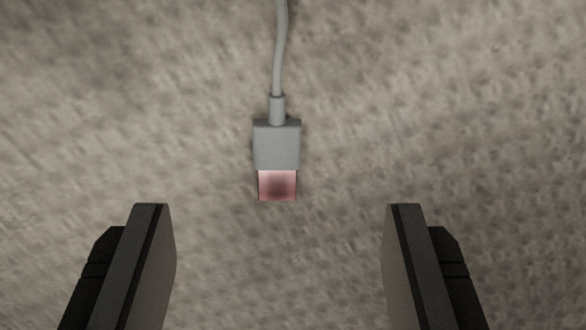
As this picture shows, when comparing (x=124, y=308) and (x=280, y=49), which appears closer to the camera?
(x=124, y=308)

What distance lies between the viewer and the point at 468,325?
10.2 centimetres

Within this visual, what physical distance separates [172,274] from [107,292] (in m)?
0.03

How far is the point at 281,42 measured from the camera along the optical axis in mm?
146

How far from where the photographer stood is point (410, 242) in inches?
4.47

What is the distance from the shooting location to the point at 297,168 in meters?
0.17

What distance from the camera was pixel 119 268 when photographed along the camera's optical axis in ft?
0.35

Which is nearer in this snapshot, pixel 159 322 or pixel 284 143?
pixel 159 322

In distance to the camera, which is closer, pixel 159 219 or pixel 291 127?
pixel 159 219

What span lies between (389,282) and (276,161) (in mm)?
56

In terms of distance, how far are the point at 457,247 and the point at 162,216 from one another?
6.4cm

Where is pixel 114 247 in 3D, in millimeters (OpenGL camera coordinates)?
(-38, -17, -118)

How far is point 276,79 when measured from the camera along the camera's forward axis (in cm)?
15.4

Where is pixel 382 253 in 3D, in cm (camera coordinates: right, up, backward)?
(2.1, -2.1, -13.4)

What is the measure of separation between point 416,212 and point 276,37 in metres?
0.06

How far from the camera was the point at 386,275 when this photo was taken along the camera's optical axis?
129mm

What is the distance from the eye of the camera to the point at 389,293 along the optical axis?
0.12 m
